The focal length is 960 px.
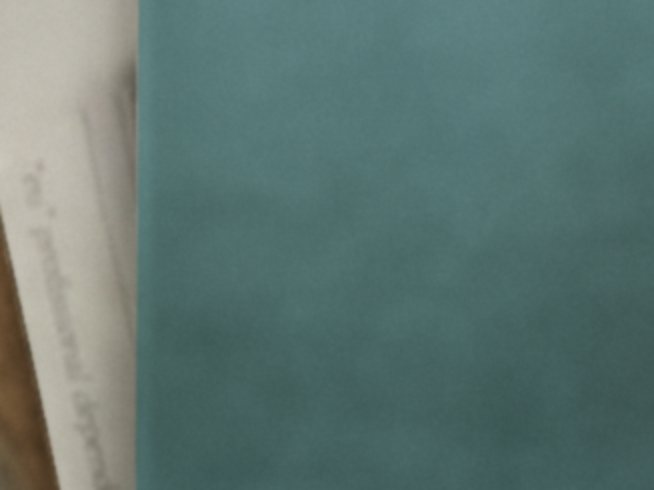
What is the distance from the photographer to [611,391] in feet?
0.397

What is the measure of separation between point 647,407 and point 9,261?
0.104 meters

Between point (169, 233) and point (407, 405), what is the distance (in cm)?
3.8

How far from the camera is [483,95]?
0.394 feet

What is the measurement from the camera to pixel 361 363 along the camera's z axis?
0.408 ft

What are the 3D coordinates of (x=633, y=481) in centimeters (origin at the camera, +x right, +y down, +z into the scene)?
(3.8, 3.0, 12.2)

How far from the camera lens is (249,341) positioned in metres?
0.126

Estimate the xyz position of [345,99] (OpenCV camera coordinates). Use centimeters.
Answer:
(0.2, -1.9, 12.2)

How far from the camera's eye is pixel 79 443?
14.5cm

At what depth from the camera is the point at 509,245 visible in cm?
12.1

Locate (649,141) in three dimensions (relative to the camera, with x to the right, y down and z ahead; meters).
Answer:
(0.040, -0.013, 0.118)

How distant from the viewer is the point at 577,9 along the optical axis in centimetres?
11.8

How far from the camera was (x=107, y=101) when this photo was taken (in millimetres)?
141

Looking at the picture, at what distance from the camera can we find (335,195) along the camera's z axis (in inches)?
4.85

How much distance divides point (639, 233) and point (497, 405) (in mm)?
28

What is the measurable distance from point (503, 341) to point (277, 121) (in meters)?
0.040

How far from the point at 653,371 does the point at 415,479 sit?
33 millimetres

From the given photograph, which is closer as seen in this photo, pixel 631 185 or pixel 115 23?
pixel 631 185
